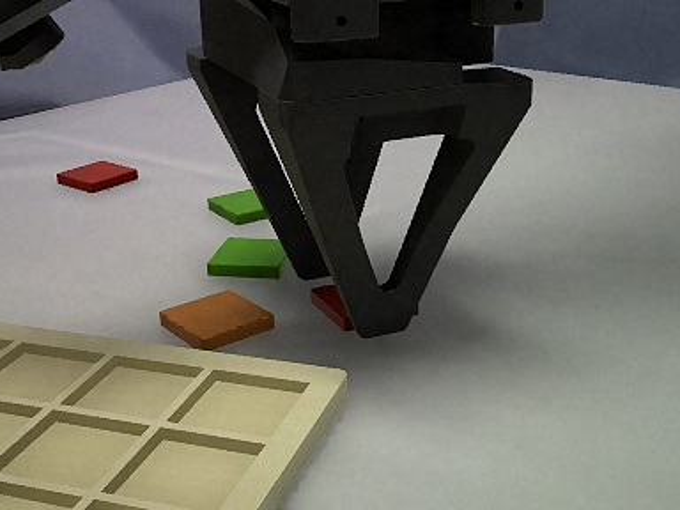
Depth difference? point (x=631, y=55) vs. point (x=307, y=48). Roughly is fine.
44 centimeters

How far does point (x=285, y=13) lie from the point of view of this shot? Roughly is fine.
26 centimeters

Which sits closer to the camera, point (x=15, y=362) or point (x=526, y=18), in this frame?
Point (x=526, y=18)

